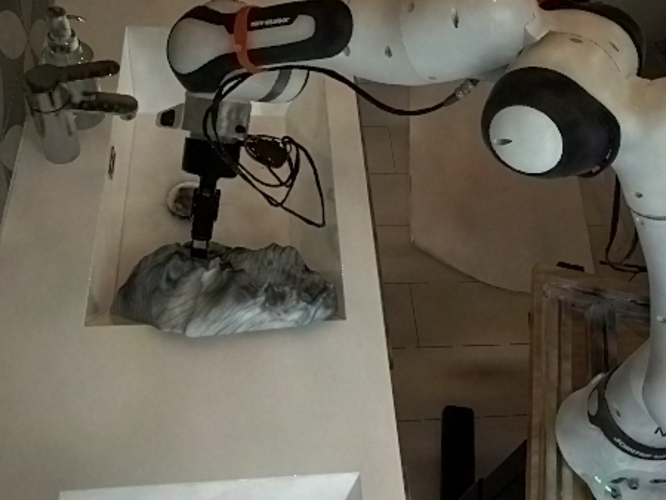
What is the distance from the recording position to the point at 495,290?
2009mm

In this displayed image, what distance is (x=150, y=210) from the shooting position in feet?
3.717

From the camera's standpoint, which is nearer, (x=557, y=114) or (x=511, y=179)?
(x=557, y=114)

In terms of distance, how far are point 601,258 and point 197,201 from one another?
157.5 cm

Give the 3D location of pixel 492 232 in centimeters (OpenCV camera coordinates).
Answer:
(48.5, -5.2, 210.5)

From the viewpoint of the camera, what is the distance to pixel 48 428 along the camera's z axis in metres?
0.816

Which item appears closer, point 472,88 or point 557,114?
point 557,114

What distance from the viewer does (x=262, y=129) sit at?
124.4cm

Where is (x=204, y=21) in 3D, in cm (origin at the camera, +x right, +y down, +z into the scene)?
(-14.2, -25.4, 76.9)

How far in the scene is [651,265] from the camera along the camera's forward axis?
0.667 metres

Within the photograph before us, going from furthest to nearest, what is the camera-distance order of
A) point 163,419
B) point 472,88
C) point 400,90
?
point 400,90, point 163,419, point 472,88

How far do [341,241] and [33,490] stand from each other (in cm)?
47.6

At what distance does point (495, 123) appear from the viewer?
0.598m

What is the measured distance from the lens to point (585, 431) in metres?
0.936

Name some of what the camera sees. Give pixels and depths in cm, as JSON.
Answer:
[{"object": "grey cloth", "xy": [274, 299], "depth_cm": 89.5}, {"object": "chrome tap", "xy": [55, 138], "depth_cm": 95.9}, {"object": "faucet handle", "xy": [43, 89], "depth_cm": 88.7}]

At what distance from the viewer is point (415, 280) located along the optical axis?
199.9 centimetres

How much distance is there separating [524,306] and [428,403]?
42.2 centimetres

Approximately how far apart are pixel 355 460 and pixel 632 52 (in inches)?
21.21
